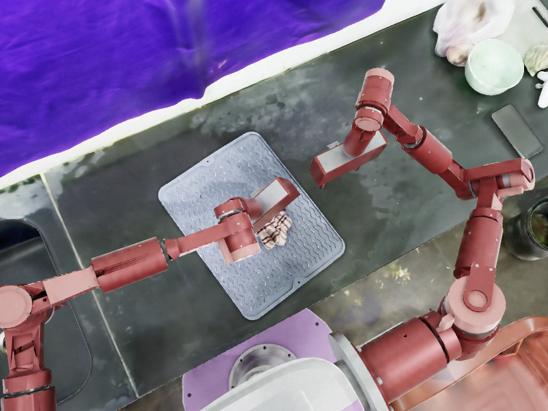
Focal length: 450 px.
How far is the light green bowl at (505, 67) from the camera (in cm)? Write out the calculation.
Actual span ≈ 15.7 cm
Edge pixels: (466, 79), (518, 53)
Span in pixels = √((518 − 466)² + (79 − 53)²) = 58 px
Depth = focal length × actual span ÷ span in pixels = 450 × 15.7 ÷ 58 = 121.8 cm
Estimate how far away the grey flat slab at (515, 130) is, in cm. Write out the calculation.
Actual span ≈ 15.4 cm
Edge pixels: (500, 109), (533, 154)
Span in pixels = √((533 − 500)² + (154 − 109)²) = 56 px
Depth = focal length × actual span ÷ span in pixels = 450 × 15.4 ÷ 56 = 123.8 cm
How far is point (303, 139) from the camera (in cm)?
117.6
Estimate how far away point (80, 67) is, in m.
0.833
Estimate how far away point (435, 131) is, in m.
1.215
